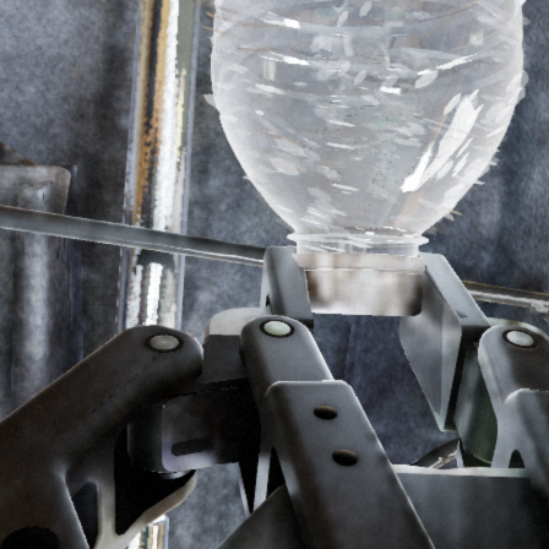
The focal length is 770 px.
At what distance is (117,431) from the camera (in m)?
0.10

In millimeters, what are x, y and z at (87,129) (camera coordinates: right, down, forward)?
(-91, -71, 374)

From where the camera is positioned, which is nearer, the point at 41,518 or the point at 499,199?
the point at 41,518

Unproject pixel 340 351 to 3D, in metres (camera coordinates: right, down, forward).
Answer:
(0.035, 0.041, 0.413)

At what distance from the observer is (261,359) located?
0.12 meters

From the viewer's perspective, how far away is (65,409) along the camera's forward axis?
0.10 meters

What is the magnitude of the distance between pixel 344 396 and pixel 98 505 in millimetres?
36

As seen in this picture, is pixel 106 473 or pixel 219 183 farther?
pixel 219 183

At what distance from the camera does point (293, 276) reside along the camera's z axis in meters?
0.15

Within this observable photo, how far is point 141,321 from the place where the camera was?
26.8cm

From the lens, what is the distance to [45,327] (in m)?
0.28

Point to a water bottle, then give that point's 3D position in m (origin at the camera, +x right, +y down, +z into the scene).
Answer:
(349, 152), at (0.014, -0.022, 0.141)

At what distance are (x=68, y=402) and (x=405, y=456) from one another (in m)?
0.23

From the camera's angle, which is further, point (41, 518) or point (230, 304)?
point (230, 304)

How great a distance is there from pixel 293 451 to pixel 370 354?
0.714 feet

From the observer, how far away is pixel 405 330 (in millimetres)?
172

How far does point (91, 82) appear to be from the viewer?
37.5 centimetres

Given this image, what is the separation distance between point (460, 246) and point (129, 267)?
145 mm
